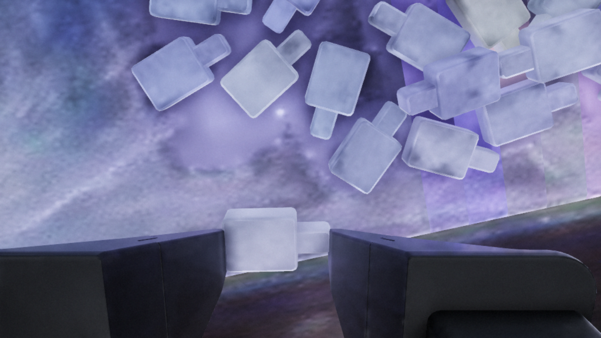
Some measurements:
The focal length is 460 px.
The range from the camera to the small whitish block at pixel (411, 40) is 15.0cm.
The range from the camera to pixel (551, 291) is 7.0cm.
The range from the camera to pixel (334, 79) is 15.4cm.
The range from the camera to pixel (462, 96) is 14.7cm.
The range from the camera to pixel (559, 276) is 6.9cm.
The range from the camera to pixel (324, 235) is 13.6cm.
From the viewpoint of this photo, pixel (597, 38) is 14.1cm away.
Pixel (445, 73) has a depth from the camera of 14.2cm.
